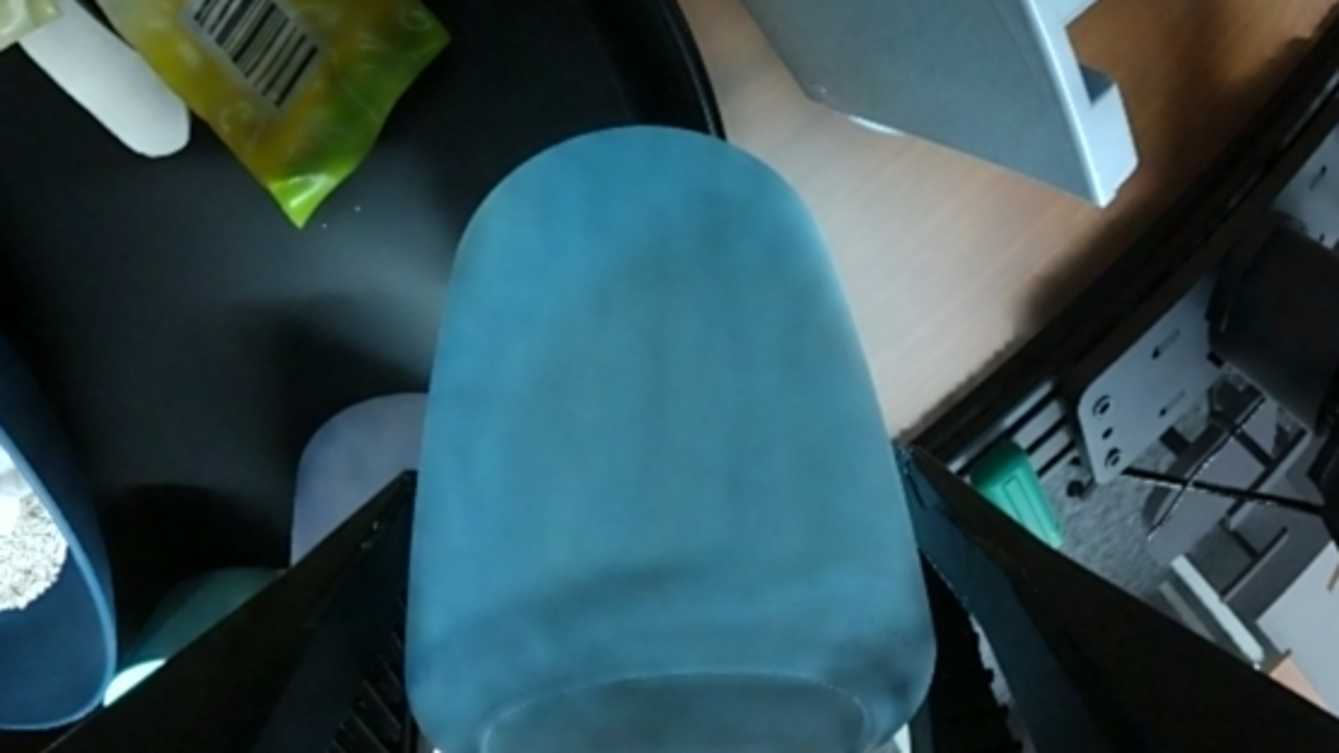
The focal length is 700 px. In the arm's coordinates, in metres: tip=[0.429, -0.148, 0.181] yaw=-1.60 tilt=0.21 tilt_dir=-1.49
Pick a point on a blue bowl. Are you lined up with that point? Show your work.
Blue bowl: at (39, 652)
Where the gripper would land: (569, 253)
Error right in the image ~ -0.216 m
Error up in the image ~ -0.100 m
Image right, in the arm's axes = (cos(yaw), sin(yaw)) = (cos(-1.60), sin(-1.60)) = (-0.029, -1.000)
Image up, in the arm's axes = (-sin(yaw), cos(yaw)) = (1.000, -0.029)
Move = error right * image right + error up * image up = -0.216 * (-0.029, -1.000) + (-0.100) * (1.000, -0.029) = (-0.094, 0.219) m
Target = tip + move = (0.429, -0.148) + (-0.094, 0.219) = (0.335, 0.071) m
Distance to move = sqrt((-0.094)**2 + 0.219**2) = 0.238 m
Lined up (within 0.02 m)? 0.238 >= 0.02, so no
